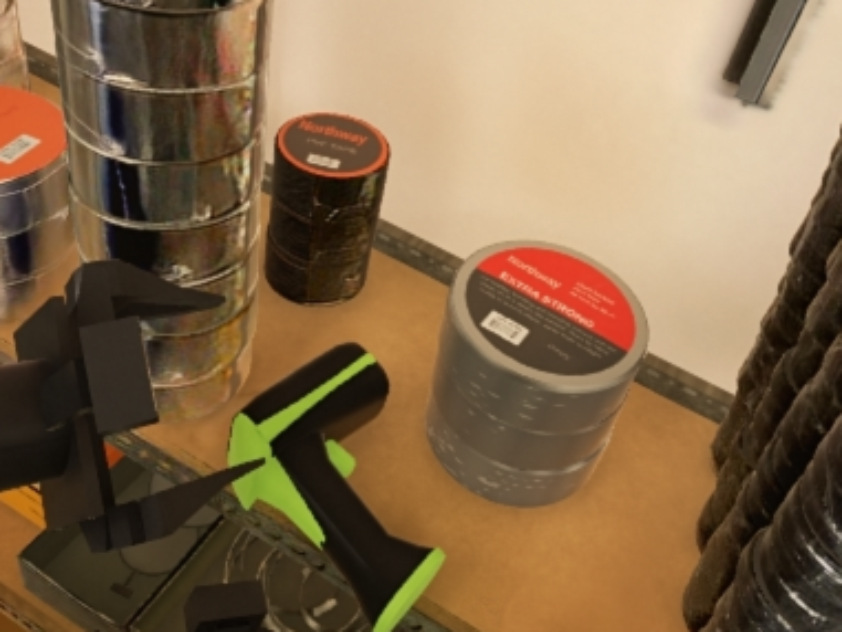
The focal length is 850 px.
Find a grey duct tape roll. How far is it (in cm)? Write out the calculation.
Pixel: (555, 372)
Endpoints: (449, 290), (631, 381)
Apparent span = √((631 - 449)² + (381 - 290)²) = 203 px
Actual span ≈ 14.3 cm
Depth = focal length · actual span / apparent span = 850 · 14.3 / 203 = 59.9 cm
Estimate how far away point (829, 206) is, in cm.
53.5
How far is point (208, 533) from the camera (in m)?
1.05
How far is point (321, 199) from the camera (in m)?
0.69
